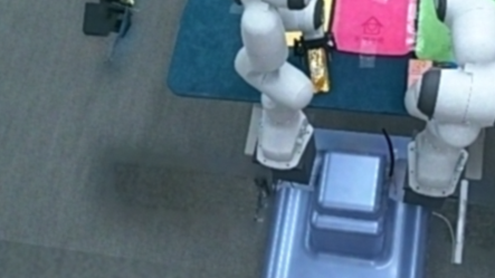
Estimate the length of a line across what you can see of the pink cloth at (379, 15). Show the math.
Real span ≈ 28.6 cm
Endpoints: (335, 12), (416, 18)
Span in the image = √((416 - 335)² + (18 - 12)²) = 81 px
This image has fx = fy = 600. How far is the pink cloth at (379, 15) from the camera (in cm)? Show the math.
Distance from the camera = focal length × real span / span in the image = 600 × 28.6 / 81 = 211.9 cm
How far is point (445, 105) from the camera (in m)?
1.267
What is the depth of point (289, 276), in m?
2.242
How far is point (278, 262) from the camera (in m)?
2.256
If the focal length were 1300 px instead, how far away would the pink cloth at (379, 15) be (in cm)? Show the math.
Distance from the camera = focal length × real span / span in the image = 1300 × 28.6 / 81 = 459.0 cm
